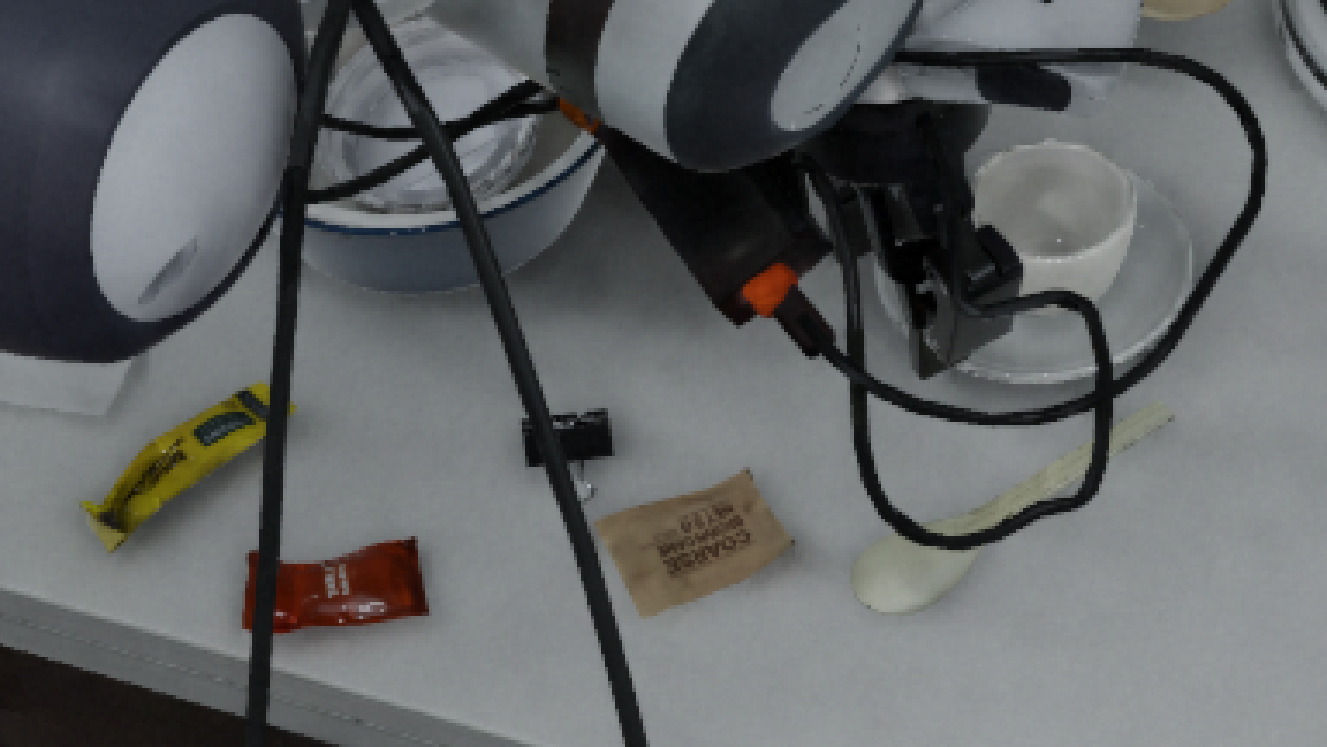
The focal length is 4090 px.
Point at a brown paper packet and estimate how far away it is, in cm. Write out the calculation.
Location: (672, 565)
Endpoints: (618, 571), (770, 510)
Span in the image = √((770 - 618)² + (571 - 510)²) = 164 px
Physical span ≈ 6.0 cm
Distance from the camera = focal length × physical span / span in the image = 4090 × 6.0 / 164 = 149.6 cm
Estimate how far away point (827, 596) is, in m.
1.483
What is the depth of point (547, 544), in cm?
150.7
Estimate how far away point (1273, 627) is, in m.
1.460
